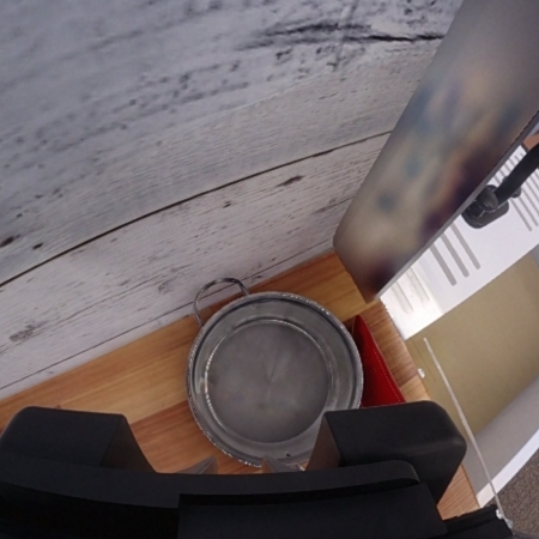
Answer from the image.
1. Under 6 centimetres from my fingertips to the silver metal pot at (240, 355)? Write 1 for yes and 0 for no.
0
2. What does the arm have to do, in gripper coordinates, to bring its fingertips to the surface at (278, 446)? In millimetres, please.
You'd move 23 millimetres right, 38 millimetres down and 44 millimetres forward.
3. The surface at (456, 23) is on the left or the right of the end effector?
The surface at (456, 23)? right.
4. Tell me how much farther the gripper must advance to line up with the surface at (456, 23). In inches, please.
About 0.4 inches along the axis.
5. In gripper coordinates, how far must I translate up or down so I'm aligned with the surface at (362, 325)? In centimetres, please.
The up/down move of the end effector in its own frame that lines it up with the surface at (362, 325) is 2.2 centimetres up.
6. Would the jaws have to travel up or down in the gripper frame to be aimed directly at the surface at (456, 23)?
In gripper coordinates, pointing straight at the surface at (456, 23) requires the gripper to move up.
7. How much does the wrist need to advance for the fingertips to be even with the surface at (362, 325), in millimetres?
That'd be 87 millimetres.
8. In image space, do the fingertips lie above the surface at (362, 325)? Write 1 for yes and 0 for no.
0.
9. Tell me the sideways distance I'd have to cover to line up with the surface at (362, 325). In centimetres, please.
That's 8.0 centimetres right.
